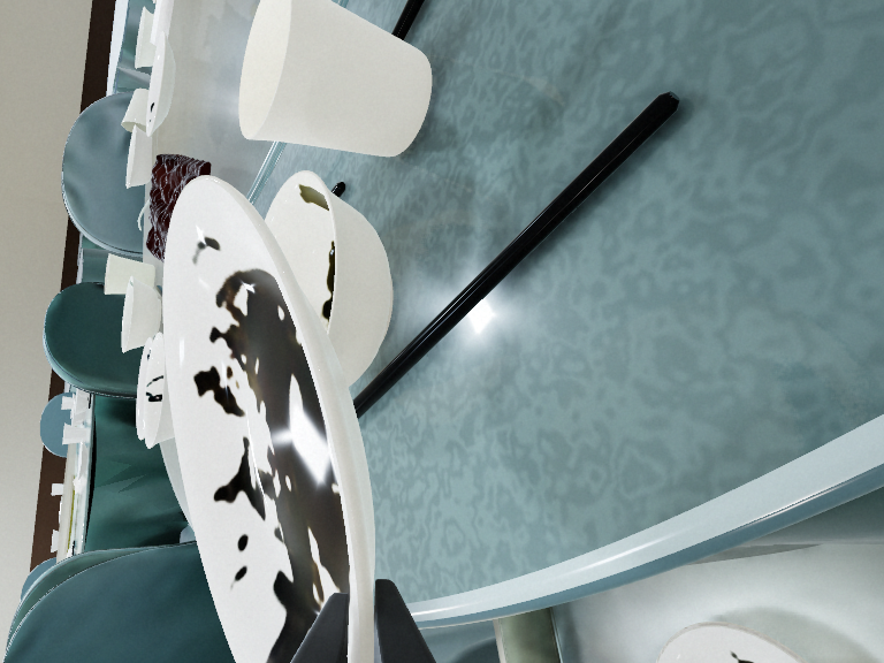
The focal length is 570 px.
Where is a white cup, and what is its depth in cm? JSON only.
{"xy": [286, 89], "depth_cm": 22.4}
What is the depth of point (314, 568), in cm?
15.1
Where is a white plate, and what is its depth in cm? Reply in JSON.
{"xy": [245, 503], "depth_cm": 19.2}
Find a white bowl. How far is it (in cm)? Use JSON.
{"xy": [134, 336], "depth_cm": 83.4}
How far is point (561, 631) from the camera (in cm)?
54.3
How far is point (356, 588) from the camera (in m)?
0.088
